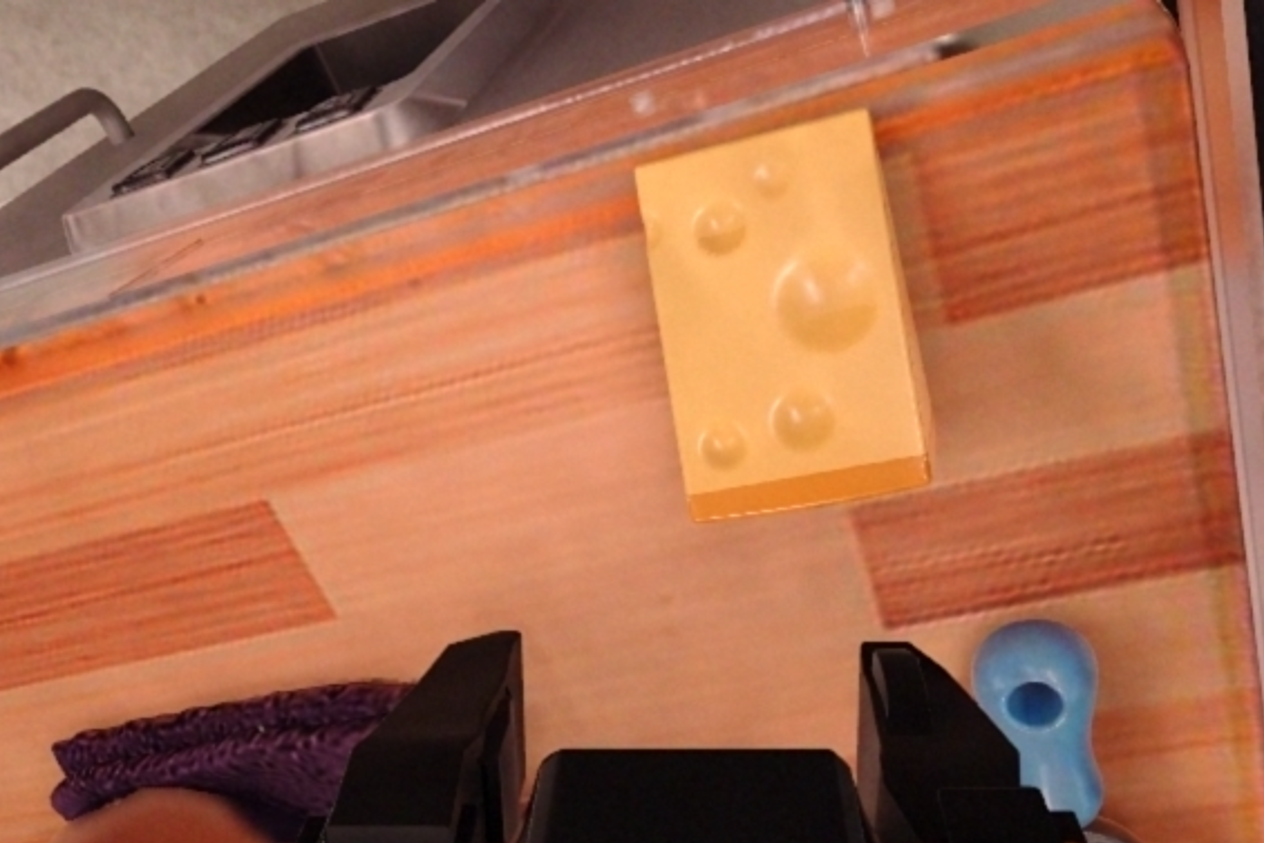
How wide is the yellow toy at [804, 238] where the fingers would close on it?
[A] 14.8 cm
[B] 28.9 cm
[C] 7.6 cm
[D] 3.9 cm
D
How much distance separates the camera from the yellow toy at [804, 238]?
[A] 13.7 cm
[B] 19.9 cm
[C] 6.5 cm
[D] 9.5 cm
B
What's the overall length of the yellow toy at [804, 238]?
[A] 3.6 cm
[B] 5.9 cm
B
